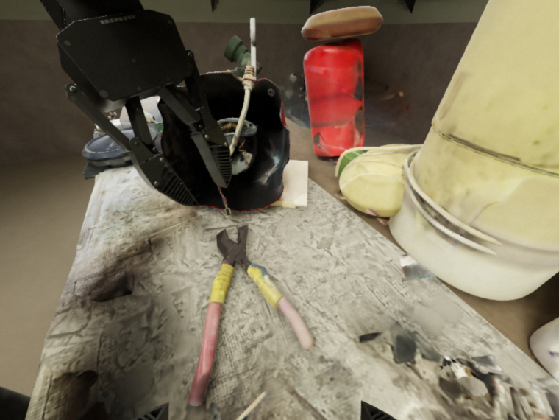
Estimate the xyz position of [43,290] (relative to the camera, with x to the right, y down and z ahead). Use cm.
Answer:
(-114.8, 39.0, 106.2)

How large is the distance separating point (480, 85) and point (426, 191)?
11.6 cm

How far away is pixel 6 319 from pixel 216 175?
1422mm

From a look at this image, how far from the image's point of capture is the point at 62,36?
0.453ft

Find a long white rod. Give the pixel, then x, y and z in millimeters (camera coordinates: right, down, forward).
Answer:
(253, 51), at (-99, -582, 818)

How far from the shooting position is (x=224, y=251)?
1.007 feet

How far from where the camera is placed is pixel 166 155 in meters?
0.356

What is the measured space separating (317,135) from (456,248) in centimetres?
35.6

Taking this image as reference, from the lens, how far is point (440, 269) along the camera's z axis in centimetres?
28.2

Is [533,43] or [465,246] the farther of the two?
[465,246]

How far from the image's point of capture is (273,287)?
0.259m

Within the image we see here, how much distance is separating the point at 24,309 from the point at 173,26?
4.824 ft

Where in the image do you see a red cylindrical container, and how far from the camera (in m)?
(343, 93), 0.449 m

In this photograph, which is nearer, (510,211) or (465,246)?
(510,211)

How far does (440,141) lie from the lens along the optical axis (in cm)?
24.9

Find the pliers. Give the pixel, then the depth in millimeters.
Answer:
[200, 379], 192 millimeters

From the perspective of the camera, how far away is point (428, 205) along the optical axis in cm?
27.4

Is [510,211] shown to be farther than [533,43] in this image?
Yes

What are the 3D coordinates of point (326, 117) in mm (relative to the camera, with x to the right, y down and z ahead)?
(101, -198, 477)

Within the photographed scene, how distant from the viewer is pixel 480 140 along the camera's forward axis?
20.9 centimetres
